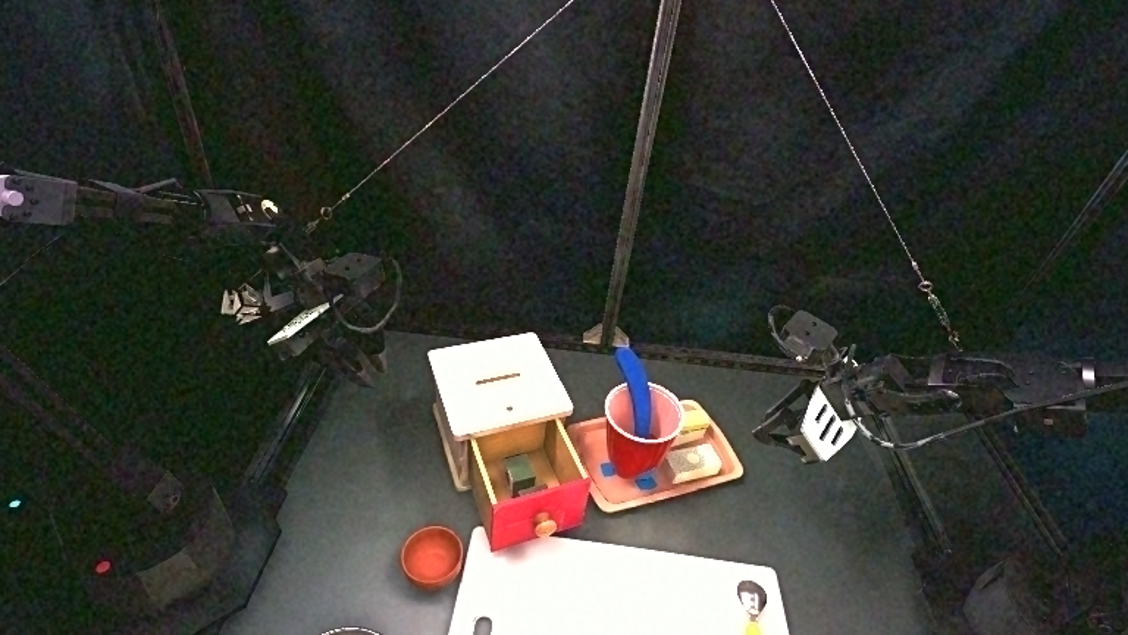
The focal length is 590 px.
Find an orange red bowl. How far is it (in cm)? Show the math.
Pixel: (429, 556)
Edge pixels: (431, 526), (431, 589)
Apparent span = 589 − 526 = 63 px
True span ≈ 6.9 cm
Distance from the camera = focal length × true span / apparent span = 590 × 6.9 / 63 = 64.6 cm
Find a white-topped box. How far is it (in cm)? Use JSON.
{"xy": [498, 413], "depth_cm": 70.1}
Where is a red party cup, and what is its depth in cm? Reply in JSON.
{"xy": [669, 412], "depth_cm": 76.2}
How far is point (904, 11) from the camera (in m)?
0.66
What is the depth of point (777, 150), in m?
0.77
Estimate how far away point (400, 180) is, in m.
0.82
